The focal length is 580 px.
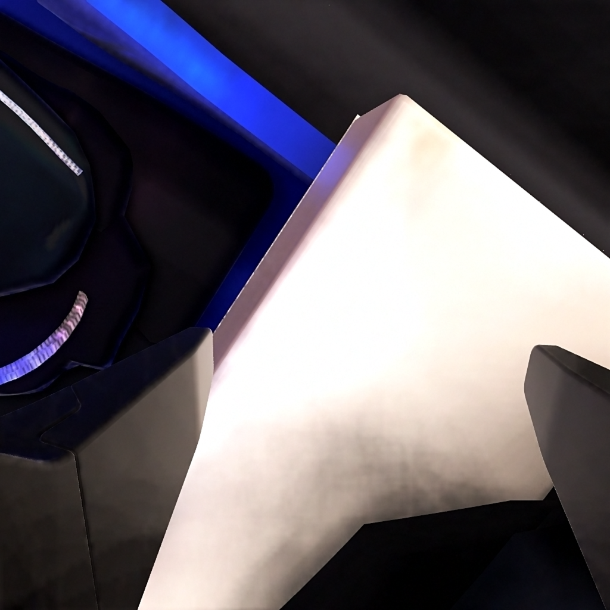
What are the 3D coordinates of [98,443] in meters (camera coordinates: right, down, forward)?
(-0.023, 0.016, 0.066)

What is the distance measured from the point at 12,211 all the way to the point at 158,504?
1.417ft

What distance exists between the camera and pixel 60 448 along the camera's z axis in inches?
2.40

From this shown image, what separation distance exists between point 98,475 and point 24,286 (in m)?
0.46

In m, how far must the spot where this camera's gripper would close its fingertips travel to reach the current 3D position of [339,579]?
0.08

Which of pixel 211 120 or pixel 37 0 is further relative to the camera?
pixel 211 120

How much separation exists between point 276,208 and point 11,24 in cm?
27.7

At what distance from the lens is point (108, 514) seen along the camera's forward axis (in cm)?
7.0

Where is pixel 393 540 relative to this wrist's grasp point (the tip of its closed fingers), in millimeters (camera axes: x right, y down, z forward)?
(12, 55, 50)

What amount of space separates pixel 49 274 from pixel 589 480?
0.46m

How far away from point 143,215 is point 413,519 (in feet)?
1.32

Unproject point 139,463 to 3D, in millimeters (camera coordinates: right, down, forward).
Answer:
(-22, 21, 77)

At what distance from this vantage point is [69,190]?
1.507 feet

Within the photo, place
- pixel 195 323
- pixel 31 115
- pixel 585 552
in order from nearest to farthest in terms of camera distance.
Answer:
1. pixel 585 552
2. pixel 31 115
3. pixel 195 323

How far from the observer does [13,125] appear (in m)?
0.44

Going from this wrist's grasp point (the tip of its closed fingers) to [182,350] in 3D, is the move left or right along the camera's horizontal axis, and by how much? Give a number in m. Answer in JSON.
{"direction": "left", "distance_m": 0.032}

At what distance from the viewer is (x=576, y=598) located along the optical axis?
0.329ft

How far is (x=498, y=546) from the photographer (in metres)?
0.16

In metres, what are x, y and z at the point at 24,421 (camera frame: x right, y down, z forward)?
(-0.032, 0.013, 0.067)

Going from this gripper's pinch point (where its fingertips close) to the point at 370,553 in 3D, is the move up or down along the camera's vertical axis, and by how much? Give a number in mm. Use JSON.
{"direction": "down", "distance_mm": 59}

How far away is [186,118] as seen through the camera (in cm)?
50.6

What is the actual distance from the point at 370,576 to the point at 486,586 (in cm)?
6.4

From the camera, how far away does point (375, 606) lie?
0.532ft

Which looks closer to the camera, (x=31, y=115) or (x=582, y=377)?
(x=582, y=377)

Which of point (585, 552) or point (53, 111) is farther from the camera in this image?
point (53, 111)

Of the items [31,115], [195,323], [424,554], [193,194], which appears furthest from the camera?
[195,323]

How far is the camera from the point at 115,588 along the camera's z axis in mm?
74
